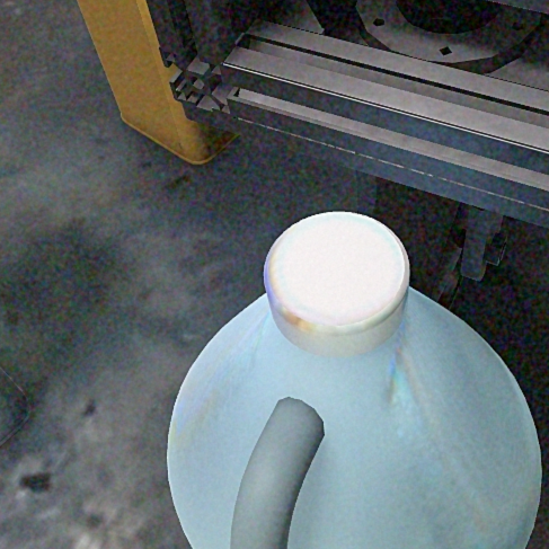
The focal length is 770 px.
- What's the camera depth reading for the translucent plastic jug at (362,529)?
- around 25.2 cm
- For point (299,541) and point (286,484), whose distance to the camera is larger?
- point (299,541)
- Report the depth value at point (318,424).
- around 23.3 cm
